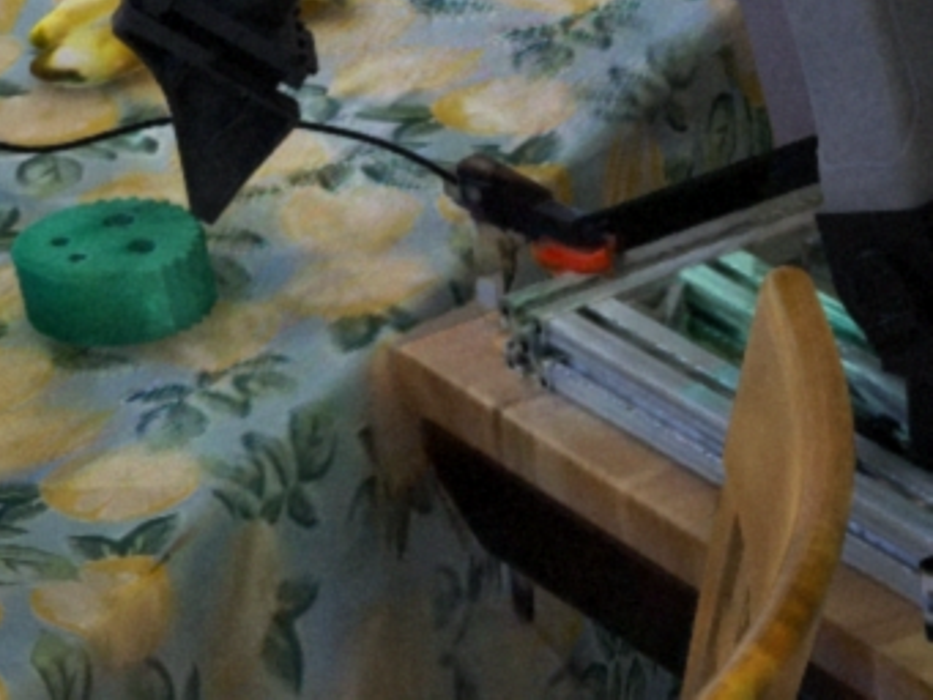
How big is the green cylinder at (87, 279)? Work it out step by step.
True size ≈ 9.3 cm
Endpoints: (22, 295), (207, 251)
Apparent size = √((207 - 22)² + (295 - 251)²) = 190 px
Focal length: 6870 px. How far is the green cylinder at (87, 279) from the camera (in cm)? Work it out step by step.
Depth = focal length · true size / apparent size = 6870 · 9.3 / 190 = 336.3 cm
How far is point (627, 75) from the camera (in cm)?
359.4
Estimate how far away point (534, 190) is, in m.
3.326
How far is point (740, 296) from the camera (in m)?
3.237
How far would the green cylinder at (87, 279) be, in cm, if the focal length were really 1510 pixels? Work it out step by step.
Depth = focal length · true size / apparent size = 1510 · 9.3 / 190 = 73.9 cm
